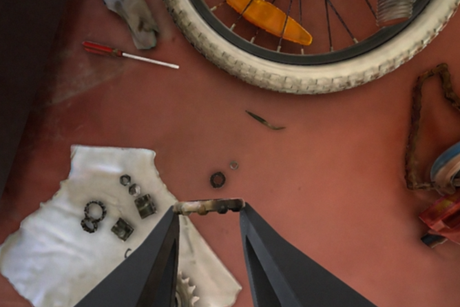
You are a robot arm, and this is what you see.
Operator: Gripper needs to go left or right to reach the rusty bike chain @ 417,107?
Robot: Right.
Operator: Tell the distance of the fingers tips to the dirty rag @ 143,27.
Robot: 0.274 m.
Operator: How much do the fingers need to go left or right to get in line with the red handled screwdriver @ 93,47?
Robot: 0.150 m to the left.
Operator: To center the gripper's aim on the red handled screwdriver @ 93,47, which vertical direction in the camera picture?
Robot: Up.
